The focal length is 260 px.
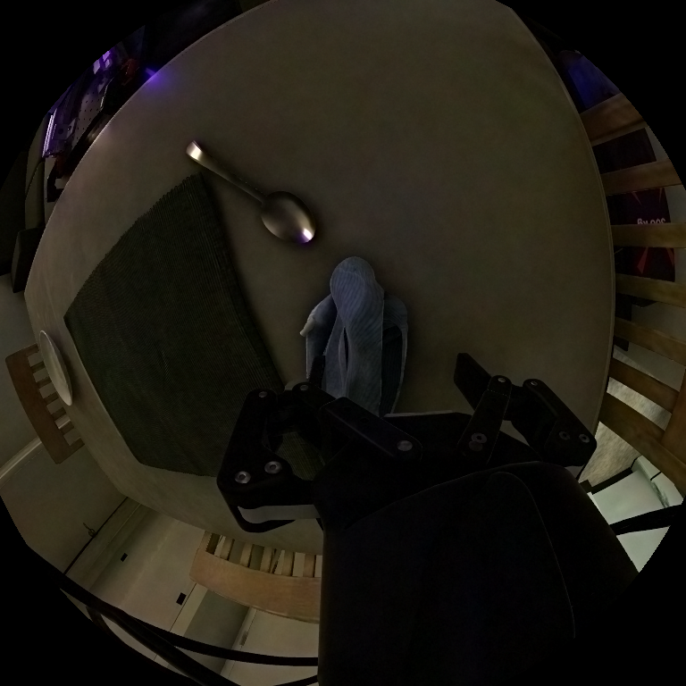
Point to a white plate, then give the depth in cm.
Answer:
(50, 352), 33.9 cm

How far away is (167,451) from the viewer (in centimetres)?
31.4

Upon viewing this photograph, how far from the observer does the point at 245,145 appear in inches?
5.98

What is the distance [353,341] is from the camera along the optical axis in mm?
139

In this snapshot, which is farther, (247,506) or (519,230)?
(519,230)

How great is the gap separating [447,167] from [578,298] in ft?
0.476

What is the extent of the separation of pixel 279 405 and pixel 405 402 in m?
0.126

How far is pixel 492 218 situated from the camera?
143 mm

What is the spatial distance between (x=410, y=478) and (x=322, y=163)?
0.621 feet

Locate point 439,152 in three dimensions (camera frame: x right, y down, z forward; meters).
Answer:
(0.065, -0.129, 0.134)

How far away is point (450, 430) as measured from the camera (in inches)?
3.41

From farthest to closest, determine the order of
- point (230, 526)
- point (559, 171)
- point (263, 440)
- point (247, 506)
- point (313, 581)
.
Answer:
point (230, 526) → point (313, 581) → point (559, 171) → point (263, 440) → point (247, 506)

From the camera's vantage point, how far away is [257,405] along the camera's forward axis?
0.333 ft

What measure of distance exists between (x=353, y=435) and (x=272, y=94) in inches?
9.47

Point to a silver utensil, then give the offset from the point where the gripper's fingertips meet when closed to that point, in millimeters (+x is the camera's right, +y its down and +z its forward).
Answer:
(274, 211), offset (-82, -106, -7)

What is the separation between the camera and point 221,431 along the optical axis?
26.0 centimetres

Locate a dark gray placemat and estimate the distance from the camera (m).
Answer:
[136, 335], 0.239 m

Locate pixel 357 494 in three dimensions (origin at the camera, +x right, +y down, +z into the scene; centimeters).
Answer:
(0.4, 4.2, 6.3)

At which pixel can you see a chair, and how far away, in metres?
(249, 591), 0.345 metres

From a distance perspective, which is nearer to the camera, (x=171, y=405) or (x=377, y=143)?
(x=377, y=143)

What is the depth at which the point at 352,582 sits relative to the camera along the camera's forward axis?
0.104ft
